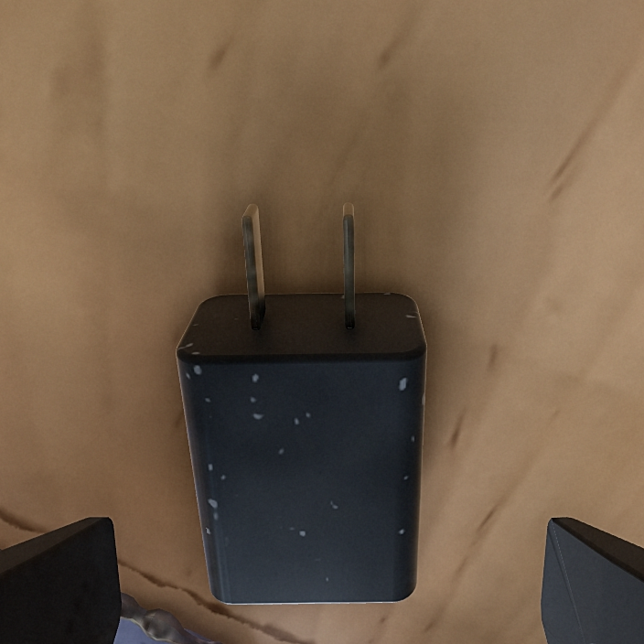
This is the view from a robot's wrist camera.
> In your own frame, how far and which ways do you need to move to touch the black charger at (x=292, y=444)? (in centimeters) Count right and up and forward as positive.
-0.5, 1.2, 0.8
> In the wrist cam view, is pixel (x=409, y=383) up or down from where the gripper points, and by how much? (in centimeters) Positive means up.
2.1
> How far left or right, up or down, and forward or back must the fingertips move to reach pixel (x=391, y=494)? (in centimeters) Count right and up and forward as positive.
0.8, 0.3, 1.0
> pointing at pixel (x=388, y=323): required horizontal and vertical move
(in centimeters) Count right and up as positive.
0.8, 2.7
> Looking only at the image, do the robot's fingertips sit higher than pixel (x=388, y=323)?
no
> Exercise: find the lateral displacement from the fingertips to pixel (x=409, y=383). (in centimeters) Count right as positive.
1.0
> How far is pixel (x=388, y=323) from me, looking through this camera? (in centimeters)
8.6
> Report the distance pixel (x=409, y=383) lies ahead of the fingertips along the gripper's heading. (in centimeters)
0.7
